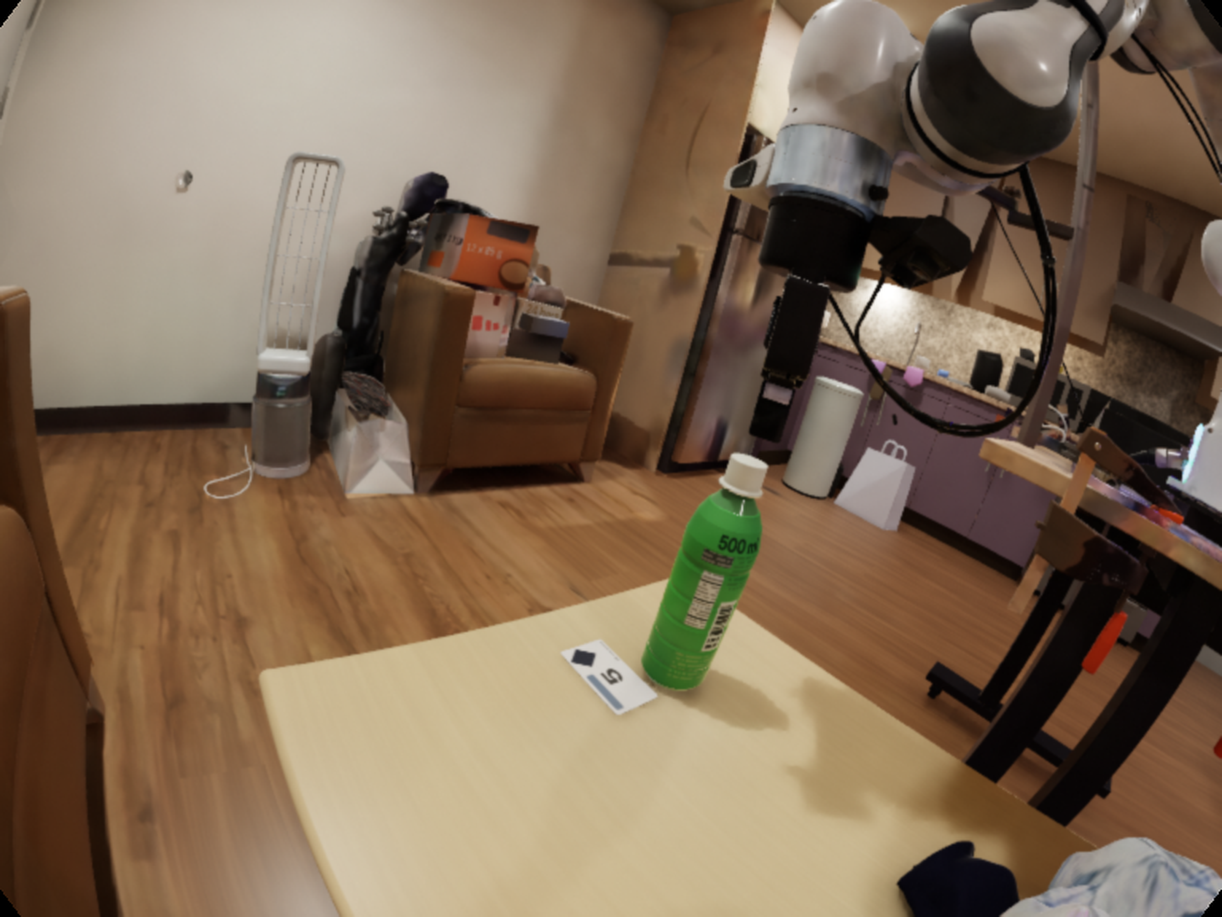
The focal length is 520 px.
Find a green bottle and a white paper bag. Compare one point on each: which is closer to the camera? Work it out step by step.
Green bottle: at (705, 607), depth ≈ 38.9 cm
White paper bag: at (387, 452), depth ≈ 152.4 cm
Compare the depths: 38.9 < 152.4
Answer: green bottle
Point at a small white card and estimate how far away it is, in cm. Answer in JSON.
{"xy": [608, 677], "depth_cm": 42.0}
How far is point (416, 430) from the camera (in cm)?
157.3
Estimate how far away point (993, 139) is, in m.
0.190
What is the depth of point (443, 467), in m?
1.628
